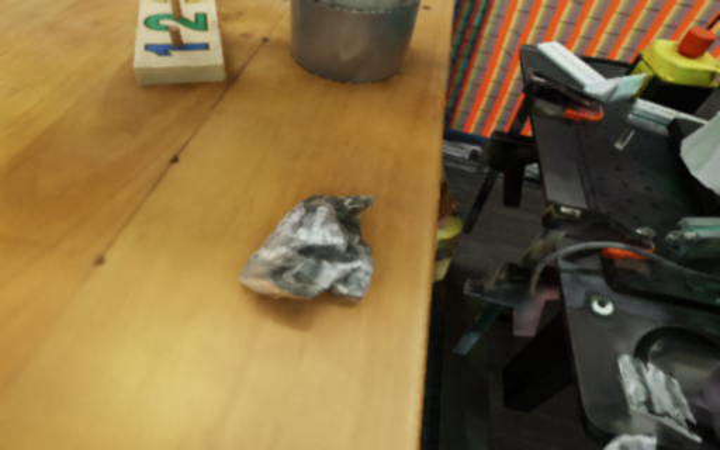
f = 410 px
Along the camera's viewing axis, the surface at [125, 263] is 18 cm out.
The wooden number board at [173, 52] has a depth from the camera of 27 cm.
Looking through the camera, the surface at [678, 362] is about 32 cm away.
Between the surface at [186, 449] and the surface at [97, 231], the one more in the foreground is the surface at [186, 449].
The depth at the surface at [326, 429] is 14 cm.
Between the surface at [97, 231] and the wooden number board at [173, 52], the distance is 14 cm.
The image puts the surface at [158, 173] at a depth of 21 cm.
